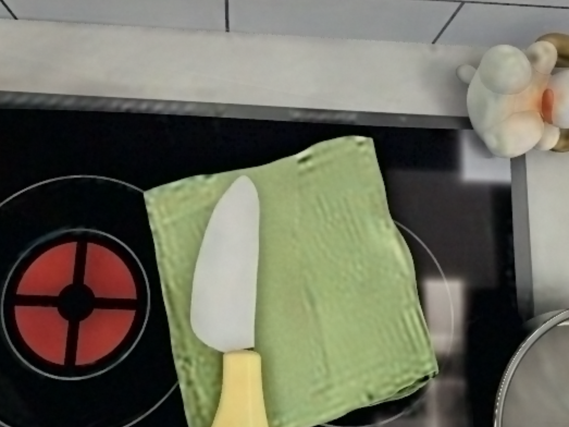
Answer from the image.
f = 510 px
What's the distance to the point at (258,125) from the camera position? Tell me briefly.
229 millimetres or so.

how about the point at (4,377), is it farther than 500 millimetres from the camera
no

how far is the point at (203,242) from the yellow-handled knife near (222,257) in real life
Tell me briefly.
approx 10 millimetres

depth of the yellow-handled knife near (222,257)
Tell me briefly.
About 205 millimetres.

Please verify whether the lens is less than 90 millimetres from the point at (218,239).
no

